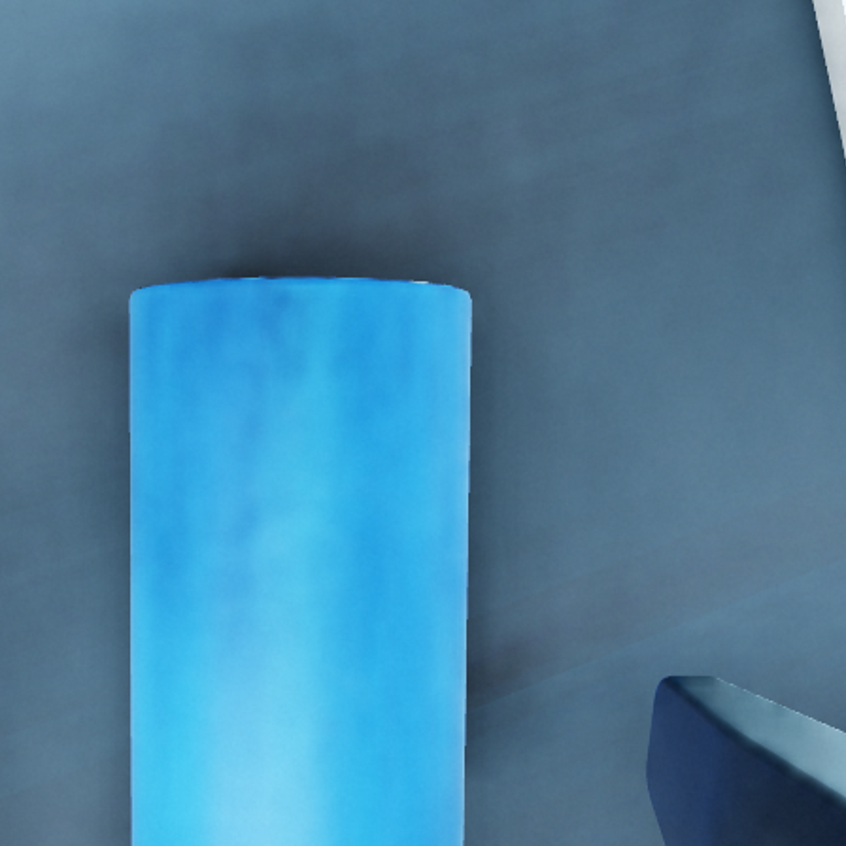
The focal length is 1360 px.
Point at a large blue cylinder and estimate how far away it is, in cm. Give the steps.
Location: (342, 820)
Opposite edges: (130, 604), (466, 604)
Size in pixels = 466 - 130 = 336 px
Actual size ~ 3.1 cm
Depth = focal length * actual size / size in pixels = 1360 * 3.1 / 336 = 12.5 cm
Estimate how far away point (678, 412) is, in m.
0.15
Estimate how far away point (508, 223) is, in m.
0.15
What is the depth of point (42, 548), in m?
0.15
